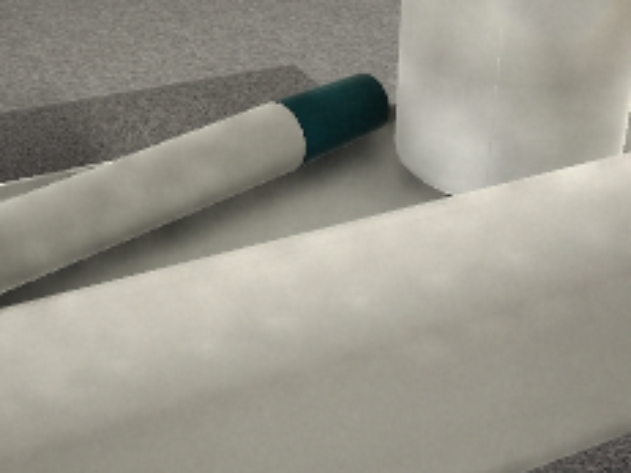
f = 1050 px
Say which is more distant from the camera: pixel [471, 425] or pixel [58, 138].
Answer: pixel [58, 138]
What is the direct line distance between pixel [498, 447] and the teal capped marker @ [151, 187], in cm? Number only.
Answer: 8.2
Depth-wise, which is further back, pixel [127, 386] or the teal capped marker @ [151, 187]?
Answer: teal capped marker @ [151, 187]
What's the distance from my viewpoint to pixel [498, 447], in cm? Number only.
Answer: 18.9
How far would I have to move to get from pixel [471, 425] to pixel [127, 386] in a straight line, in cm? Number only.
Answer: 6.5
